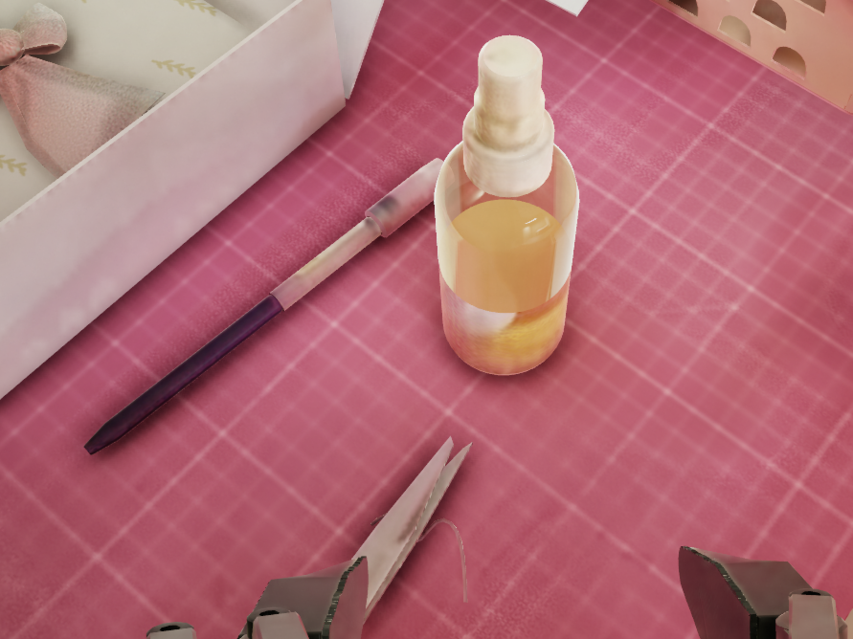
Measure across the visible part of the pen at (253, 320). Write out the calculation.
Real size ≈ 11.7 cm
Endpoints: (87, 451), (377, 223)
Size in the image = sqrt((377 - 87)^2 + (451 - 223)^2) = 369 px
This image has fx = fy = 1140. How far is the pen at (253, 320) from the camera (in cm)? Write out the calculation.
Depth = focal length * real size / size in the image = 1140 * 11.7 / 369 = 36.1 cm
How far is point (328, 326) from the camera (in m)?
0.380
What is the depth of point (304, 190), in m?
0.408
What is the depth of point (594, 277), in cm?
39.3
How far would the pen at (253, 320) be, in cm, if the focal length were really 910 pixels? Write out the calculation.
Depth = focal length * real size / size in the image = 910 * 11.7 / 369 = 28.9 cm
